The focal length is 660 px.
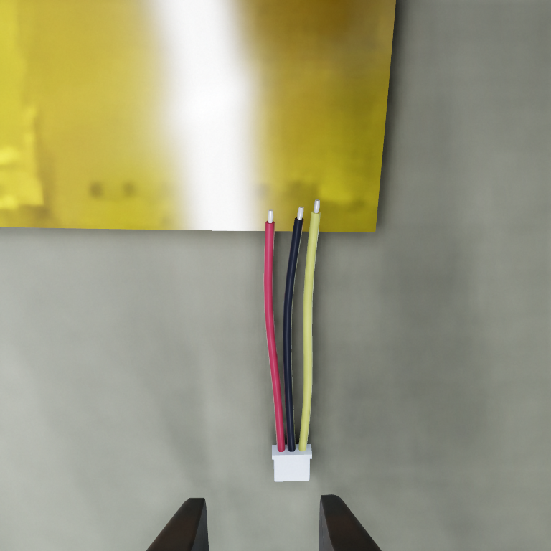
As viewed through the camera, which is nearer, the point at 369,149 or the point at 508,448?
the point at 369,149

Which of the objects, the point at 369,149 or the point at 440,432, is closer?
the point at 369,149

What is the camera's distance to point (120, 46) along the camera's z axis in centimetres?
8.8

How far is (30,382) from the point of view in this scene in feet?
0.362

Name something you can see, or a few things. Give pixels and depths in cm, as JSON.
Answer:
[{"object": "wired plug", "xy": [290, 455], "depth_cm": 11.2}]

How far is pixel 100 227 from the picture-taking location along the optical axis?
9.7 cm

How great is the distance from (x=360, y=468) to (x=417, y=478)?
1.1cm

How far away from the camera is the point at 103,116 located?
0.091 metres

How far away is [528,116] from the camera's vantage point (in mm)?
95

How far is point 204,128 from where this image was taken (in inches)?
3.61

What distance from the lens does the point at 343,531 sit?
92 millimetres

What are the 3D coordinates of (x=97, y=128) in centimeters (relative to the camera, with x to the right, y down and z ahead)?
(-2.5, -2.0, 9.2)

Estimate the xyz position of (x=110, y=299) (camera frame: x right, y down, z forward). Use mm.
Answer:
(-26, 4, 105)

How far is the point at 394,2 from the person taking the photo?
0.278ft
